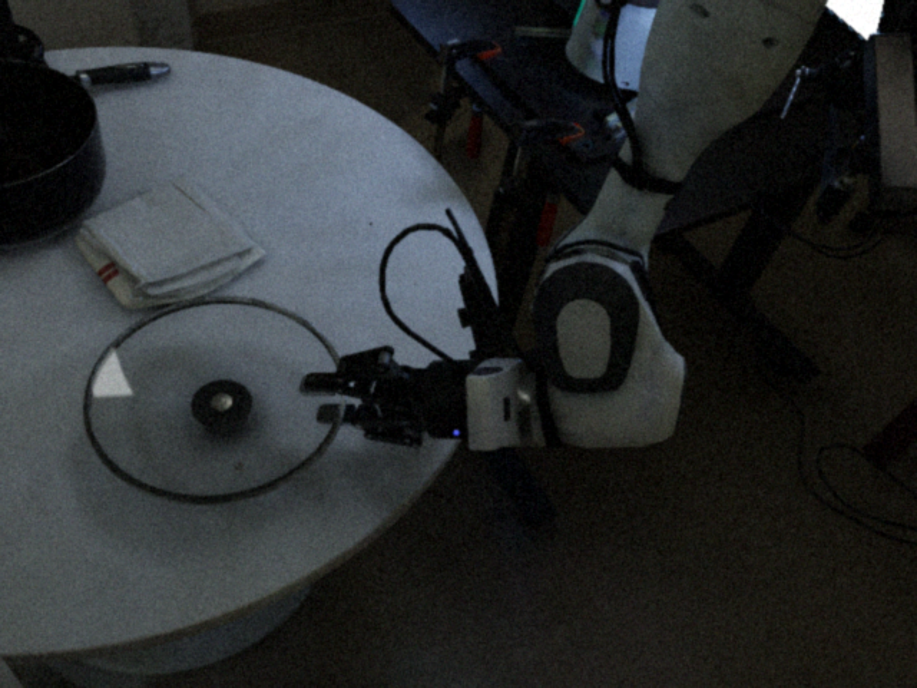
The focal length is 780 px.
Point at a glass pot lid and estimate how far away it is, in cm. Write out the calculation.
Location: (225, 409)
Endpoints: (83, 401), (346, 401)
Size in pixels = 346 − 83 = 263 px
Actual size ≈ 24.7 cm
Depth = focal length × actual size / size in pixels = 780 × 24.7 / 263 = 73.3 cm
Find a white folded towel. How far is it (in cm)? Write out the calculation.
Location: (138, 251)
Endpoints: (101, 278), (230, 216)
Size in pixels = √((230 − 101)² + (278 − 216)²) = 143 px
Actual size ≈ 16.5 cm
Depth = focal length × actual size / size in pixels = 780 × 16.5 / 143 = 90.0 cm
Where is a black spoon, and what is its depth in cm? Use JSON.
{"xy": [143, 75], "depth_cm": 112.6}
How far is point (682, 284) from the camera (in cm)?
212.4
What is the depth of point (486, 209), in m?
2.19
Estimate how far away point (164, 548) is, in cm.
71.6
